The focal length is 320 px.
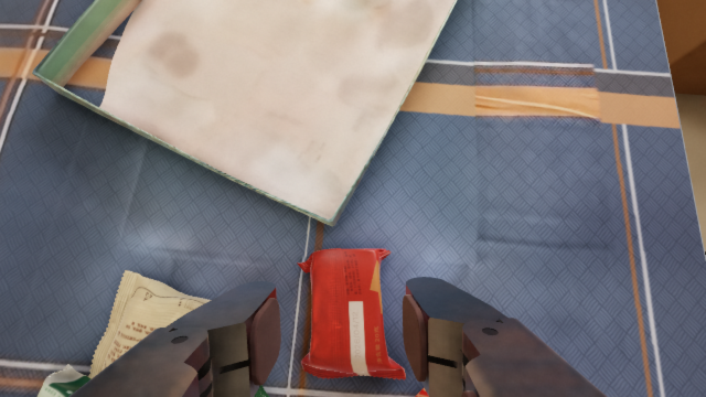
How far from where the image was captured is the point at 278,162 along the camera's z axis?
0.765 feet

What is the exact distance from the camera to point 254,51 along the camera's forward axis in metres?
0.257

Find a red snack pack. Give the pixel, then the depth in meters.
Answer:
(361, 350), 0.184 meters

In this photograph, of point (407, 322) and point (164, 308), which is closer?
point (407, 322)

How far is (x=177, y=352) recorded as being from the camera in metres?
0.101

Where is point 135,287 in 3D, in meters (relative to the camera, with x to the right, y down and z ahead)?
(-0.140, 0.057, 0.208)

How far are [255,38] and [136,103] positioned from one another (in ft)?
0.341

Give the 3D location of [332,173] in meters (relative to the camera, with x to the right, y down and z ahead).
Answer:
(-0.015, -0.018, 0.231)

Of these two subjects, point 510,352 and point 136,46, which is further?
point 136,46

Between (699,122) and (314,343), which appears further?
(699,122)

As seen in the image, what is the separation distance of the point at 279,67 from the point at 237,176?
0.093 metres

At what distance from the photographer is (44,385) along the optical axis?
0.177m

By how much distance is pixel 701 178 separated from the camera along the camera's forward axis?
3.344 ft

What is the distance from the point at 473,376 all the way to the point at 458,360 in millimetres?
36

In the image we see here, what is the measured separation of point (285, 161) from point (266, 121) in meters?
0.035

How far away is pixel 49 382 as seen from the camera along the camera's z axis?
0.587 ft

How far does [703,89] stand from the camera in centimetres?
106.2

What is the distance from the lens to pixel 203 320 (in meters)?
0.125
